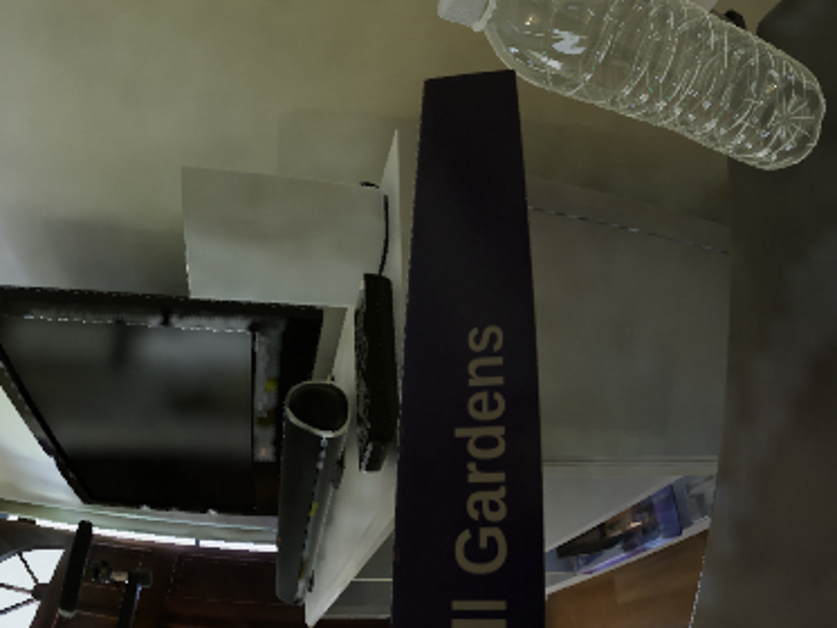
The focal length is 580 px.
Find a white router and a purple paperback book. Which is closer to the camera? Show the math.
White router: pixel (232, 241), depth ≈ 47.2 cm
Purple paperback book: pixel (474, 469), depth ≈ 9.8 cm
Comparison: 9.8 < 47.2
Closer to the camera: purple paperback book
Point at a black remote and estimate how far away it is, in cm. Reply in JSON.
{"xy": [373, 447], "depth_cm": 39.1}
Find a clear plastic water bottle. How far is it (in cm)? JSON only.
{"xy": [548, 19], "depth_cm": 18.6}
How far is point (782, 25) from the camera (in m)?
0.25
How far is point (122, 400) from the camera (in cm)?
82.4
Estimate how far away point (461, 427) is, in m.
0.10
